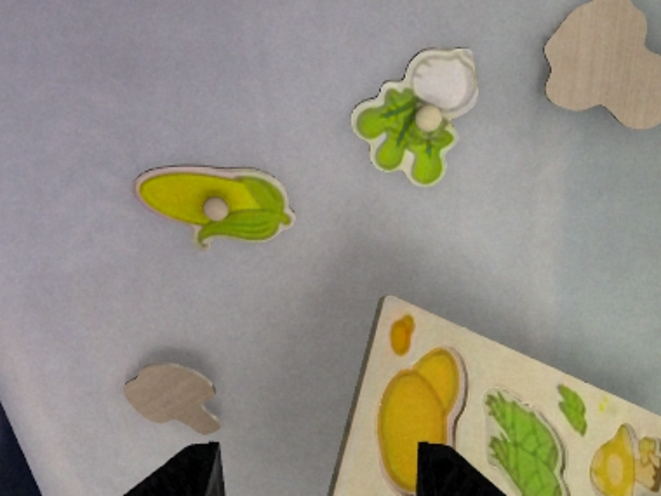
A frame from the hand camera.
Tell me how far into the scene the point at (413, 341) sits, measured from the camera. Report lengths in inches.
11.5 in

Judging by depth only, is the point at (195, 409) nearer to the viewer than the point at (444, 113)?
Nope

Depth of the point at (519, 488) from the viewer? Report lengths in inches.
12.2 in

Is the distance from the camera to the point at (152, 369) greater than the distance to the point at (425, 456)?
Yep

